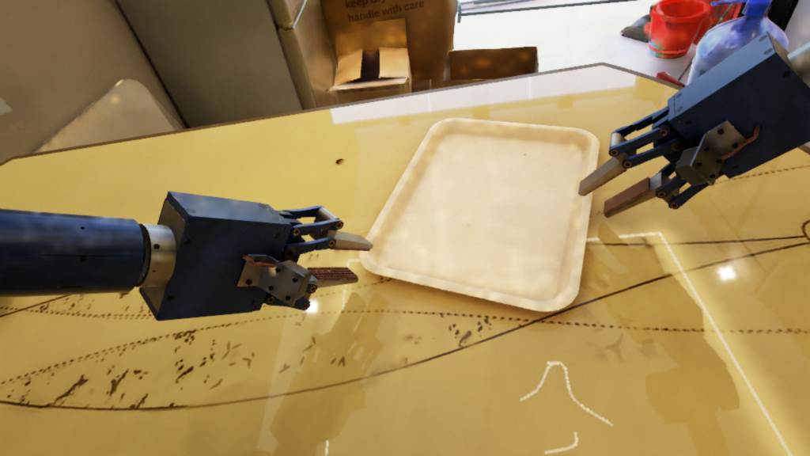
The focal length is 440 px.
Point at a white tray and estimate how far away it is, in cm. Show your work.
Pixel: (527, 224)
Edge pixels: (390, 195), (588, 224)
Size in pixels = √((588 − 390)² + (224 − 195)²) = 200 px
Real size ≈ 22.9 cm
Distance from the camera = focal length × real size / size in pixels = 440 × 22.9 / 200 = 50.4 cm
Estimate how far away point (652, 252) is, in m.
0.450
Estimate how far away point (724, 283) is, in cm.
41.4
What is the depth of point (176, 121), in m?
1.622
